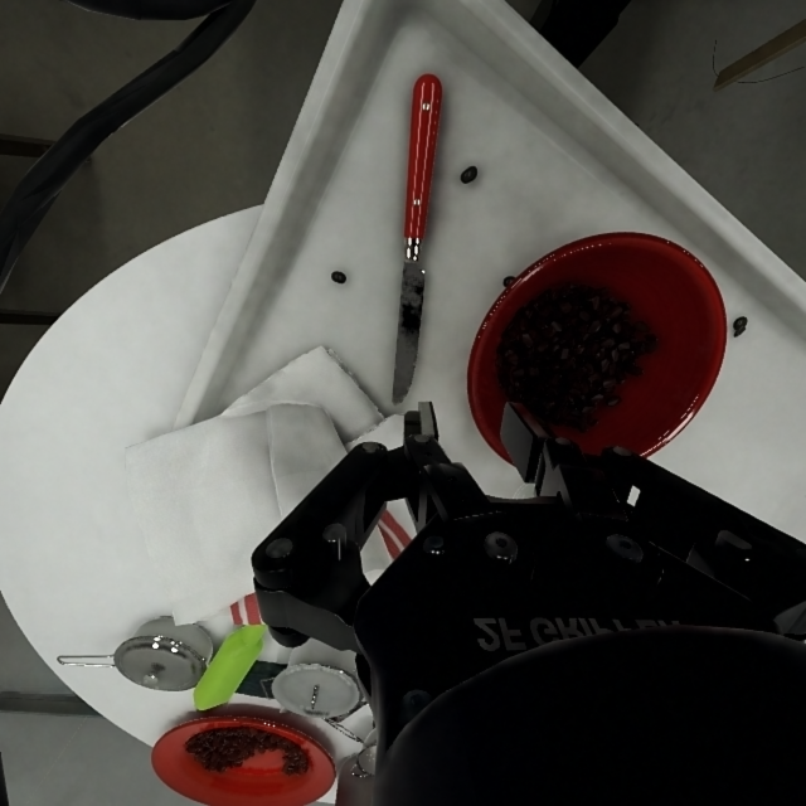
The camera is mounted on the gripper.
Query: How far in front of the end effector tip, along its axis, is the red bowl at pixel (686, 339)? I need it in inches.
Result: Approximately 2.7 in.
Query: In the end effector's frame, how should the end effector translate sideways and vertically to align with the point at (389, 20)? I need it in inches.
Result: 1.5 in left, then 7.8 in up.
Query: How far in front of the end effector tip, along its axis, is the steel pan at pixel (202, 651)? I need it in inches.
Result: Approximately 3.8 in.
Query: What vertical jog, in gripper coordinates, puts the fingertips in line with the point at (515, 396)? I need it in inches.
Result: 0.9 in down.
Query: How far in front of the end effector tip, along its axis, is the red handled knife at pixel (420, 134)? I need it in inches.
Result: Approximately 3.9 in.
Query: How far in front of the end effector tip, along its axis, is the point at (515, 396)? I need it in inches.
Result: Approximately 3.6 in.
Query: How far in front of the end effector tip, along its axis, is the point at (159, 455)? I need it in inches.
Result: Approximately 3.1 in.
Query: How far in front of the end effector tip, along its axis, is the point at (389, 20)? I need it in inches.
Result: Approximately 4.2 in.
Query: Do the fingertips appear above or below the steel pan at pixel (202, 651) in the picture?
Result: Above.
